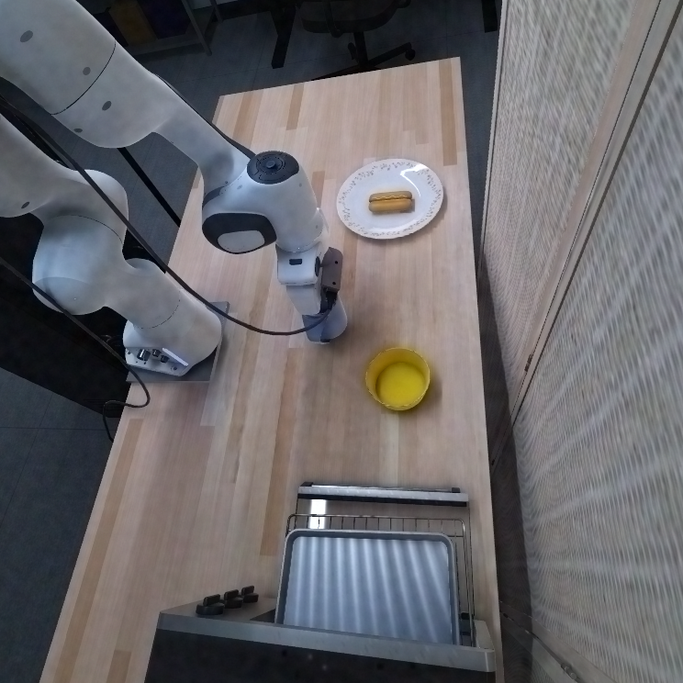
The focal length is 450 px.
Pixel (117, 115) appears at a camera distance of 492 mm.
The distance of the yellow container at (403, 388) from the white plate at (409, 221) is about 415 mm.
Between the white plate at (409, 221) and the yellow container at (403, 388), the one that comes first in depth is the yellow container.
